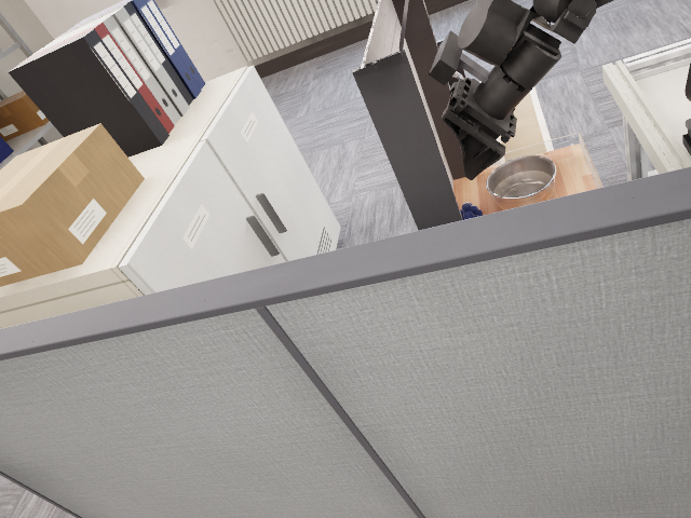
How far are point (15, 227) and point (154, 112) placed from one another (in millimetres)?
524

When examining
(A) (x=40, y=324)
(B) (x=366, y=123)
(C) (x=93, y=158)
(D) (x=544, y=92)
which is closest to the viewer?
(A) (x=40, y=324)

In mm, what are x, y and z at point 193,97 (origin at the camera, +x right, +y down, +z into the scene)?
(-446, -477, 1545)

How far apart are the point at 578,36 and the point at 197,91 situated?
122.5 centimetres

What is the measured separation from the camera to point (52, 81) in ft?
4.154

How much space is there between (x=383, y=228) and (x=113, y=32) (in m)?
1.051

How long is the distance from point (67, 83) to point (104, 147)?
0.272m

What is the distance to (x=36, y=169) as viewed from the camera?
105.9 centimetres

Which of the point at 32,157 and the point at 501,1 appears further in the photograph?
the point at 32,157

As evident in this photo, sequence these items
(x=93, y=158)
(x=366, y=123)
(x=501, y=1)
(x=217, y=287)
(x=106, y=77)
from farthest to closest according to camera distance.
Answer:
(x=366, y=123)
(x=106, y=77)
(x=93, y=158)
(x=217, y=287)
(x=501, y=1)

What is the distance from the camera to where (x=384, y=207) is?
2021mm

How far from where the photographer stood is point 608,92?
1972 mm

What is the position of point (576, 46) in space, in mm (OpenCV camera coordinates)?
(1062, -975, 2335)

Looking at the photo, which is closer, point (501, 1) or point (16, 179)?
point (501, 1)

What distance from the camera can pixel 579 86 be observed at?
208.3cm

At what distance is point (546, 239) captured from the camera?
51.1 centimetres

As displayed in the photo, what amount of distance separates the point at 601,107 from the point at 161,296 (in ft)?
5.965

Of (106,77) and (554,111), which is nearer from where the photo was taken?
(106,77)

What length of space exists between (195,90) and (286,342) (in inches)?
44.31

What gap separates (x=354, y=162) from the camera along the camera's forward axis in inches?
94.01

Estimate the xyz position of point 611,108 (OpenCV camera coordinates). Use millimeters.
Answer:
(994, -561, 1888)

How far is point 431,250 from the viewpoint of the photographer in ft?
1.864

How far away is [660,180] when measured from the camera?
0.503 m
